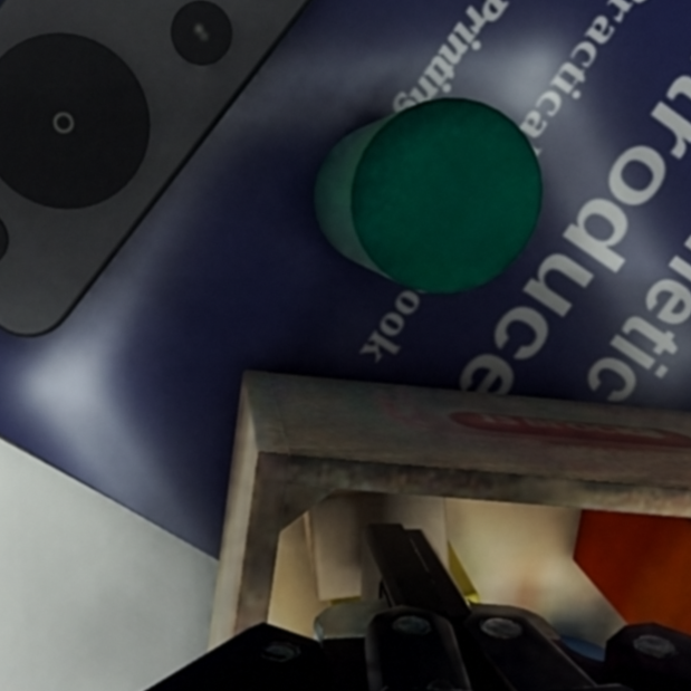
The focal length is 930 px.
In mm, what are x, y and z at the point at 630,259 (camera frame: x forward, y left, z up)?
(213, -63, 19)

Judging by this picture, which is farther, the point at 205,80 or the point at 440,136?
the point at 205,80

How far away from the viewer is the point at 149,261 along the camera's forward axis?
197mm

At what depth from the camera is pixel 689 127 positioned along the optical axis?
0.685ft

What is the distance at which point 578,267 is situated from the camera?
211mm

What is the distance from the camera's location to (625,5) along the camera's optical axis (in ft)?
0.66

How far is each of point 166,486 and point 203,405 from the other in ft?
0.07

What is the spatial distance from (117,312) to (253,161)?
0.04m

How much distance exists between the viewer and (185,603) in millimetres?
261

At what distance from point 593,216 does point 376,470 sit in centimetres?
9.0

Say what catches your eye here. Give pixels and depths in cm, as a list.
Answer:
- green cylinder (474, 166): 14.7 cm

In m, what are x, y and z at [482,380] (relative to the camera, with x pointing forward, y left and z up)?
(0.213, -0.031, -0.008)

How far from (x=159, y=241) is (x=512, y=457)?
87 millimetres

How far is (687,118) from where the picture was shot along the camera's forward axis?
208mm

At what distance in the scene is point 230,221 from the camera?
0.651ft

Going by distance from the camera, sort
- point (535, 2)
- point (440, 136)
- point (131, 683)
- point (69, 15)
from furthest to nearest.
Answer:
point (131, 683), point (535, 2), point (69, 15), point (440, 136)

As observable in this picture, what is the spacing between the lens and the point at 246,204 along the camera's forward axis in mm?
198
